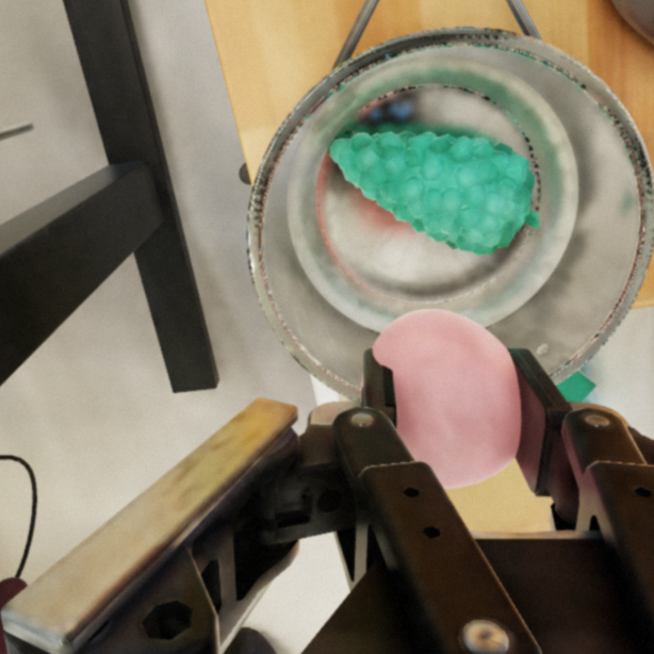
Measured from the camera, the spot at <254, 403> is 0.119 m away.
Depth comparison of the spot at <404, 327> and the spot at <486, 301>: the farther is the spot at <486, 301>.
From where the picture was taken, the spot at <497, 295> is about 0.261 m away.
In camera coordinates, the spot at <508, 459> has a depth of 0.148 m.
By my estimate, the spot at <348, 105> is 0.230 m from the camera.
From the lens, the spot at <25, 242> is about 0.487 m away.
